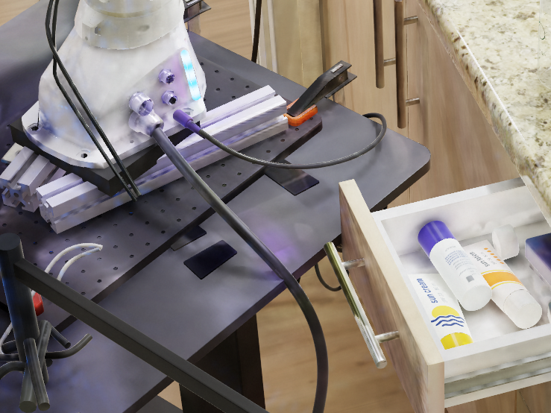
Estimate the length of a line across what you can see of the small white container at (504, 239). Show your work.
Actual size ~ 3.7 cm
Endpoints: (500, 225), (510, 257)
Size in the image = sqrt((510 - 500)**2 + (257 - 225)**2) = 34 px
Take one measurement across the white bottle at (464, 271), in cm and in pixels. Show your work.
Actual size ~ 3.5 cm
Endpoints: (447, 283), (474, 265)
Size in the image = sqrt((474 - 447)**2 + (283 - 265)**2) = 32 px
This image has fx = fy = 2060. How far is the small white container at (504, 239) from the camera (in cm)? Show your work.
Distance = focal length * actual size / size in the image = 2060 * 3.7 / 34 = 224.2 cm
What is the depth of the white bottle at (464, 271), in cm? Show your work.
Distance = focal length * actual size / size in the image = 2060 * 3.5 / 32 = 225.3 cm
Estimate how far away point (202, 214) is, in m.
2.33
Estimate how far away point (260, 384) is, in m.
2.83
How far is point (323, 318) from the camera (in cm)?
325.1
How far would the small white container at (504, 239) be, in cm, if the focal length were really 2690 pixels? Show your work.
Distance = focal length * actual size / size in the image = 2690 * 3.7 / 34 = 292.7 cm
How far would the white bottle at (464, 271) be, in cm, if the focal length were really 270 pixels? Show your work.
Distance = focal length * actual size / size in the image = 270 * 3.5 / 32 = 29.5 cm
